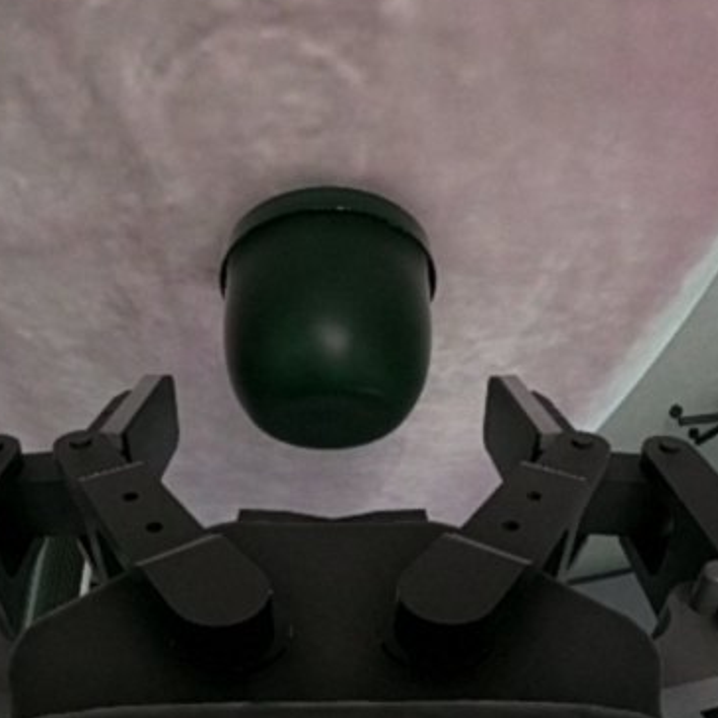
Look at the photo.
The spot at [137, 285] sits 221 mm from the camera.
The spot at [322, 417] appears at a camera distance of 171 mm.
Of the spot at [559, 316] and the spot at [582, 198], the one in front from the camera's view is the spot at [582, 198].
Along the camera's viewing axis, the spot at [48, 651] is 54 mm out.
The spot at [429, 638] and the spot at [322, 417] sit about 117 mm from each other.
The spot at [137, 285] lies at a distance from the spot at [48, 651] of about 189 mm.
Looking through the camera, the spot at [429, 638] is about 57 mm away.
